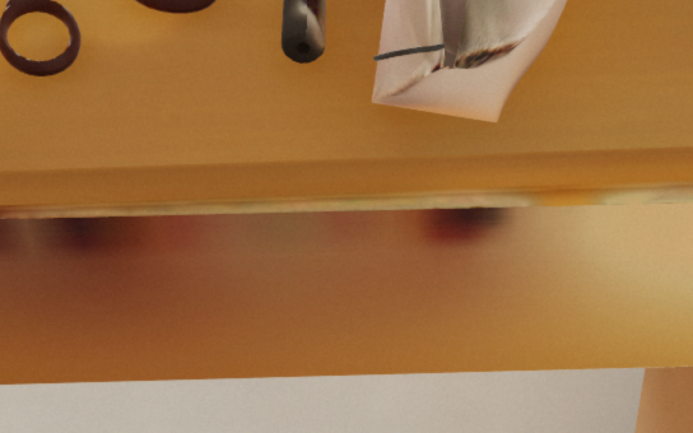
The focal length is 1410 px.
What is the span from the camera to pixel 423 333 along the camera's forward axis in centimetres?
61.4

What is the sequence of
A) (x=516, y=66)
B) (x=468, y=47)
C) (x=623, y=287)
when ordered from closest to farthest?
(x=468, y=47)
(x=516, y=66)
(x=623, y=287)

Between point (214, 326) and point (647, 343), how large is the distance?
0.190 m

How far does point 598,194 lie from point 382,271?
95 millimetres

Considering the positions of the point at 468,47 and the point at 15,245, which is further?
the point at 15,245

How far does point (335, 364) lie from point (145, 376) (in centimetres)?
8.5

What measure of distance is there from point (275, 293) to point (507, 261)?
0.099 m

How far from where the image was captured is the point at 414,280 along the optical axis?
59.2 cm

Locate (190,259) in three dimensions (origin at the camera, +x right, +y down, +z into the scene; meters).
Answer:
(-0.064, 0.018, 0.583)

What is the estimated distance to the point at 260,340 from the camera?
618 millimetres

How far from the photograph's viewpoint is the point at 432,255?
58.2cm

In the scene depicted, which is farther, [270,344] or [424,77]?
[270,344]

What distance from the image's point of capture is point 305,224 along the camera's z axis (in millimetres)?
570

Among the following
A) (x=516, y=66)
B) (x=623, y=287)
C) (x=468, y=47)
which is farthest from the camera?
(x=623, y=287)

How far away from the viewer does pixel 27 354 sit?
0.623 meters

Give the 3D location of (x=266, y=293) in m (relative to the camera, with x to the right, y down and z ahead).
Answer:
(-0.034, 0.033, 0.597)

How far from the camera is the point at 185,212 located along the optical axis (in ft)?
1.863

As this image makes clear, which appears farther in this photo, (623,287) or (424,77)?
(623,287)

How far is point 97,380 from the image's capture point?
635 mm

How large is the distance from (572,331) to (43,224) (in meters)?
0.229

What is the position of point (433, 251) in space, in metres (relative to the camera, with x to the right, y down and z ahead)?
(0.036, 0.014, 0.581)

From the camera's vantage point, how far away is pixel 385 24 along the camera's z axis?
22.66 inches

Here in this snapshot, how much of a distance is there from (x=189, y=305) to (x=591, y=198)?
0.176 metres
